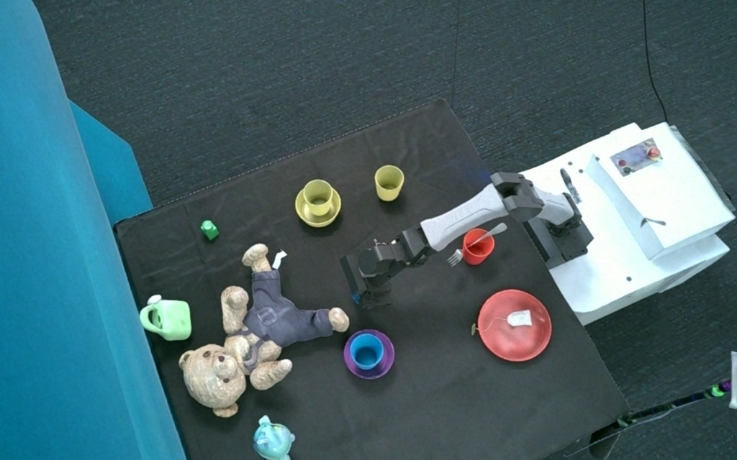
does the camera sit more than 3m from the red plate located at <524, 344> Answer: nope
Find the distance between the red plate located at <524, 344> and the yellow cup located at <389, 182>. Use metres. Answer: about 0.56m
In this picture, how far from the camera is the yellow cup located at <389, 182>, in metres? Answer: about 1.68m
